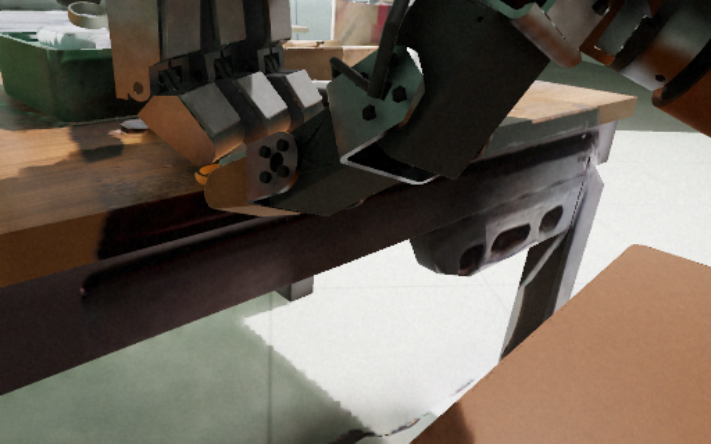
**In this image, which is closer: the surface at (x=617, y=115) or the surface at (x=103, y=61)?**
The surface at (x=103, y=61).

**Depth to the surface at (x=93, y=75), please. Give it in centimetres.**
28.2 centimetres.

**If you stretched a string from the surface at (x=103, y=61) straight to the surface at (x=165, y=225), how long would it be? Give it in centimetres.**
13.7 centimetres.

